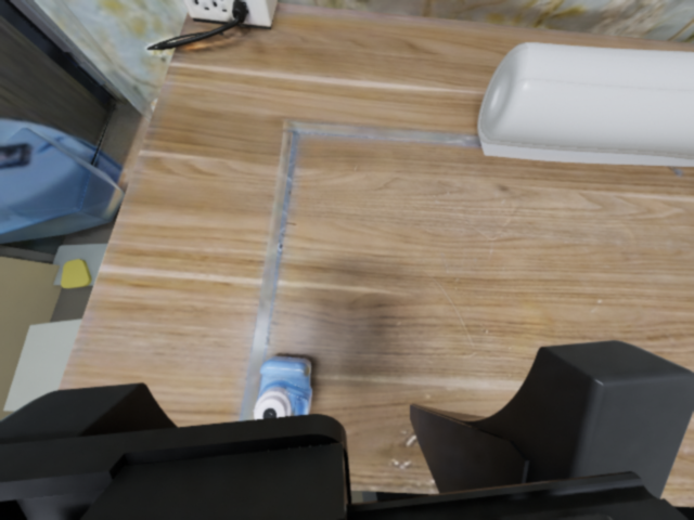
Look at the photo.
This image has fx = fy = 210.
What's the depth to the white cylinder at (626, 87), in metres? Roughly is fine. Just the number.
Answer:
0.25
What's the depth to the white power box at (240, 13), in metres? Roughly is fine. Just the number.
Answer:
0.34
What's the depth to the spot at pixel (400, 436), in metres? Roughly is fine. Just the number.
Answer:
0.24
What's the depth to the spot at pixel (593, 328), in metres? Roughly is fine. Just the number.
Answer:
0.28
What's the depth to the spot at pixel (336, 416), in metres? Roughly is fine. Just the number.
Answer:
0.24
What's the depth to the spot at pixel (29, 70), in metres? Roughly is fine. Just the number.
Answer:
0.98
